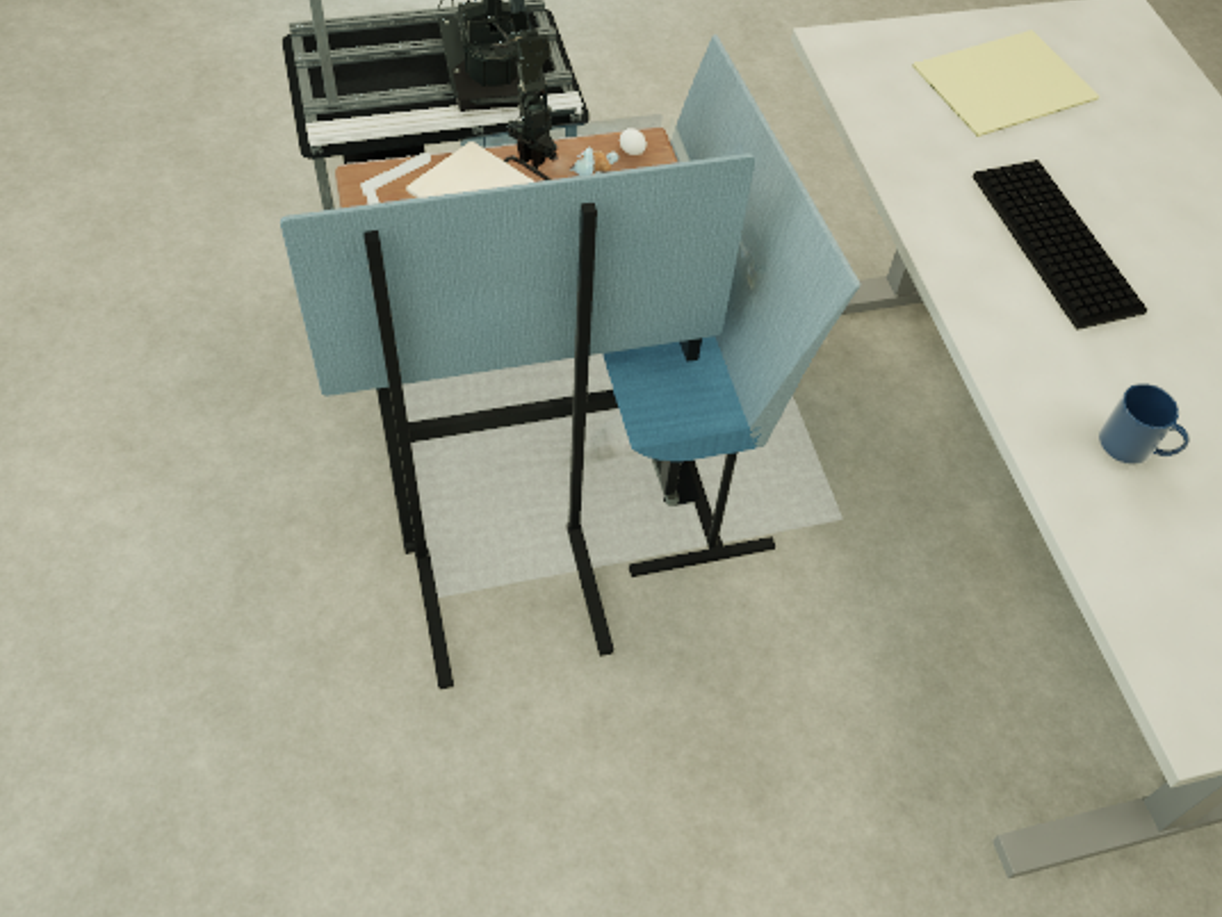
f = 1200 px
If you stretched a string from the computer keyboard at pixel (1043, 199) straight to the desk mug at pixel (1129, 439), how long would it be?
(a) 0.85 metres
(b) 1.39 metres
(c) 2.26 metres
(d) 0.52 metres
d
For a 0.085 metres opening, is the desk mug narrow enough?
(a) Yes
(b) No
b
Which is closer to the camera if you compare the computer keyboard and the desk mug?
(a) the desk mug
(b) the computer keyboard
a
